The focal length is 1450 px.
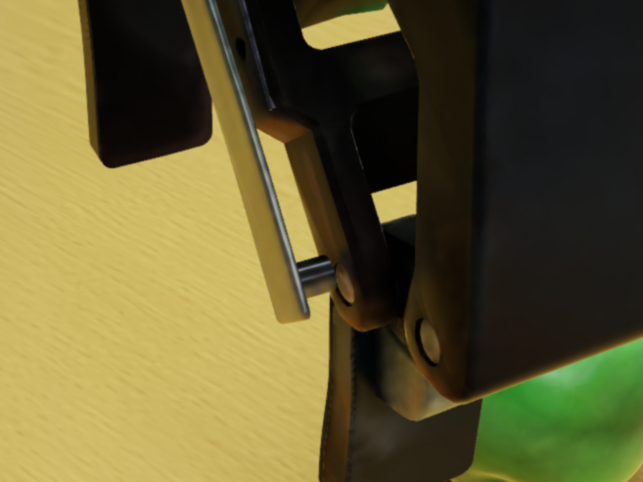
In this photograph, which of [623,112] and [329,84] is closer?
[623,112]

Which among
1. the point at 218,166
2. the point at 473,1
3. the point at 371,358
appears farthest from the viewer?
the point at 218,166

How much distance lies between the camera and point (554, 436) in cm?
40.1

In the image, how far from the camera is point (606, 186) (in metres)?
0.145

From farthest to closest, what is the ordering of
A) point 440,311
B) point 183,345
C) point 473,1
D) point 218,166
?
point 218,166
point 183,345
point 440,311
point 473,1

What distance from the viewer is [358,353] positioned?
0.181m

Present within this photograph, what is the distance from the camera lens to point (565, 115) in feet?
0.452

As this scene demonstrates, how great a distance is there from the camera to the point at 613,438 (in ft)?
1.334

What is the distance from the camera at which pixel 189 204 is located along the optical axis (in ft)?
1.893

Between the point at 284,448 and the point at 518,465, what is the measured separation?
0.089 meters

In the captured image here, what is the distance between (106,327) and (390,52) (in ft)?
1.176

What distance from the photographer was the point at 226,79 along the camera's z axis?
0.165 m

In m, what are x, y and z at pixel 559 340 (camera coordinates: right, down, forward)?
(0.025, 0.011, 0.153)

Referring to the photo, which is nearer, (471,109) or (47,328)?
(471,109)

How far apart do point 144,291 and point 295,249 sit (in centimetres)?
6.1

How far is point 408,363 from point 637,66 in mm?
50

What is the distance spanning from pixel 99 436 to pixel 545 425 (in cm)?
15.1

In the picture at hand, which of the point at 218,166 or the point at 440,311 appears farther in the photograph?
the point at 218,166

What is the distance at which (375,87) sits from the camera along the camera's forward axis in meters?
0.169

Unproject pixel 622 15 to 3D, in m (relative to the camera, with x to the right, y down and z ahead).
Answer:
(0.028, -0.021, 0.136)

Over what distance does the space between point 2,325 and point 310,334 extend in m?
0.109

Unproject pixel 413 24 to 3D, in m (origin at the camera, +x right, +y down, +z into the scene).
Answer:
(0.009, -0.021, 0.139)

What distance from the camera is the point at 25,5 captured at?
71.4cm
